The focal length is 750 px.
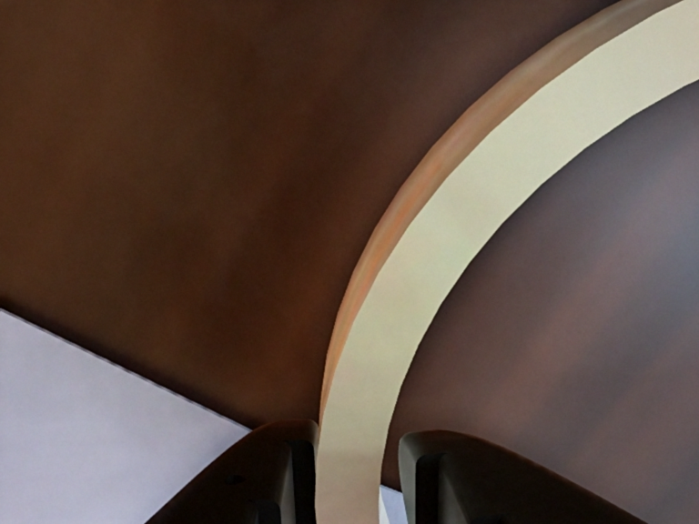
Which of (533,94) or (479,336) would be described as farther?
(479,336)

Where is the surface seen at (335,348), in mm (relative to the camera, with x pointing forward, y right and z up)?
(65, -1, -7)

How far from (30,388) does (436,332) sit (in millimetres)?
44

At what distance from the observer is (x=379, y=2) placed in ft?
0.23

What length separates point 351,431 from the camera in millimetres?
63

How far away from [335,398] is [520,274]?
2.8 cm

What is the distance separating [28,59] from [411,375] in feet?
0.17

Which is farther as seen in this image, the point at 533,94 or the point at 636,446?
the point at 636,446

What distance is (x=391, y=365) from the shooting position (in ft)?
0.20

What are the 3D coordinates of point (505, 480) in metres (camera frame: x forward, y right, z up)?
(0.058, 0.012, -0.017)

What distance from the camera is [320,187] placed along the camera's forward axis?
76 millimetres

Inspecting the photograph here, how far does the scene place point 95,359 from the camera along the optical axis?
80 millimetres

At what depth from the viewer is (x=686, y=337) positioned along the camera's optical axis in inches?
3.21

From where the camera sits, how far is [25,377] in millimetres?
81

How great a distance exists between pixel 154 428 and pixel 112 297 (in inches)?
0.60

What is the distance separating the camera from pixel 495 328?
0.08 m
